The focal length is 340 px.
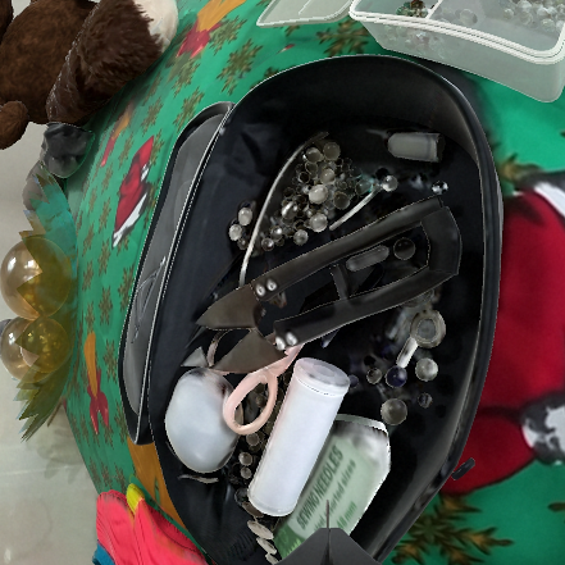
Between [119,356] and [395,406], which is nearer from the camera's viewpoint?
[395,406]

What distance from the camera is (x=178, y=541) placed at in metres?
0.181

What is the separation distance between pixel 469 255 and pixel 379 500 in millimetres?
90

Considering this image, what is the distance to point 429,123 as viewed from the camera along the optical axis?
0.102 meters

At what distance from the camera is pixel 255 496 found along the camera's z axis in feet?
0.345

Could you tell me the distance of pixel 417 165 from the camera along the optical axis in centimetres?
10.6

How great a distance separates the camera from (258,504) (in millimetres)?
103

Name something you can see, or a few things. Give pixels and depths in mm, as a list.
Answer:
- brown teddy bear (81, 65): 338 mm
- black thread snips (221, 314): 128 mm
- white thread spool (323, 390): 96 mm
- clear compartment bead box (474, 9): 87 mm
- pink-handled small scissors (274, 370): 112 mm

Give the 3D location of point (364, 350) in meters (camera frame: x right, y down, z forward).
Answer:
(0.028, 0.023, 0.112)

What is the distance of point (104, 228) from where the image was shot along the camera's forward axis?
1.139 ft

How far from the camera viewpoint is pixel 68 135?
16.91 inches

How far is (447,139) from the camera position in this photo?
0.099 metres

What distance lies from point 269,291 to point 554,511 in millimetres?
120

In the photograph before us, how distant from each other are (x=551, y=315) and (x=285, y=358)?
0.086 metres

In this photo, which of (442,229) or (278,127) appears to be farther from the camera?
(278,127)

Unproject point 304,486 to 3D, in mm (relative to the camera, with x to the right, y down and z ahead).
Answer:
(6, 75, 109)

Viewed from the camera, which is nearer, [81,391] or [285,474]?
[285,474]
